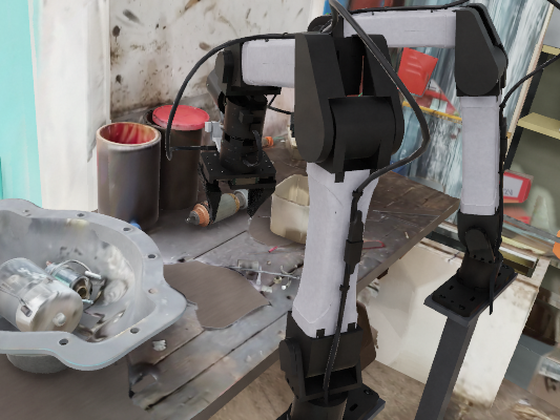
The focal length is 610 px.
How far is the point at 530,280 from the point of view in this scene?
1597 mm

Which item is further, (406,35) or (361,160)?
(406,35)

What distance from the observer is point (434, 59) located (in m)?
1.69

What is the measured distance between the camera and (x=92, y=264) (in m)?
0.86

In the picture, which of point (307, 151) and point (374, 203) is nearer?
point (307, 151)

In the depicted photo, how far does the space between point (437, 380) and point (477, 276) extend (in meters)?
0.25

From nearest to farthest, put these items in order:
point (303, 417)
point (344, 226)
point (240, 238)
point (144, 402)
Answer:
1. point (344, 226)
2. point (303, 417)
3. point (144, 402)
4. point (240, 238)

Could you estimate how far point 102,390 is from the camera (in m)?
0.77

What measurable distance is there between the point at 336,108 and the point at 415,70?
123.3cm

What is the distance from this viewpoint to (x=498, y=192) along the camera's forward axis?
1.00 metres

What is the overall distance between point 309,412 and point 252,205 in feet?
1.15

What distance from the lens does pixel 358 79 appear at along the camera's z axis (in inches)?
25.07

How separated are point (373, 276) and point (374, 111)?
563 mm

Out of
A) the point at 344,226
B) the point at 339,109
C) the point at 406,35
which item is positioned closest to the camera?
the point at 339,109

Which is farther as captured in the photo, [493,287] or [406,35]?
[493,287]

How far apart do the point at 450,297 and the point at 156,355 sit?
1.614 ft

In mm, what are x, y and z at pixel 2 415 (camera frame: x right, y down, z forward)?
(-327, 242, 717)

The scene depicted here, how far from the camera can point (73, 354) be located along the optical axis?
2.087ft

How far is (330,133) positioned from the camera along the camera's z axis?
56.6 centimetres

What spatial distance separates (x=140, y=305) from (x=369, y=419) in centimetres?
32.5

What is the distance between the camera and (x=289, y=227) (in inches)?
44.66

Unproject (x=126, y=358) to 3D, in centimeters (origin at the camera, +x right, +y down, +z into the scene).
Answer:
(-20.8, 20.1, 82.4)

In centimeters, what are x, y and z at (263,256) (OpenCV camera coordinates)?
(-3.0, 8.3, 108.5)
